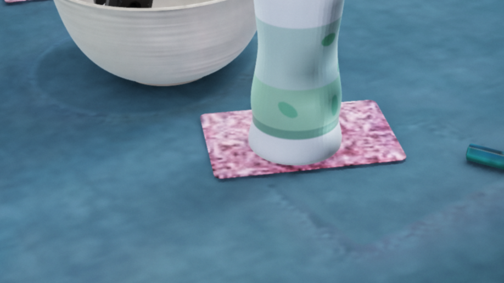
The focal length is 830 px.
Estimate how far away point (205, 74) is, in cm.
41.8
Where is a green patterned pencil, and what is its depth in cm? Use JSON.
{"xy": [490, 156], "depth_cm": 35.1}
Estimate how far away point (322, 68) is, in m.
0.338
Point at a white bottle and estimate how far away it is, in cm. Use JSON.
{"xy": [290, 18], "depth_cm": 32.2}
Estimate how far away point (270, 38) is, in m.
0.333
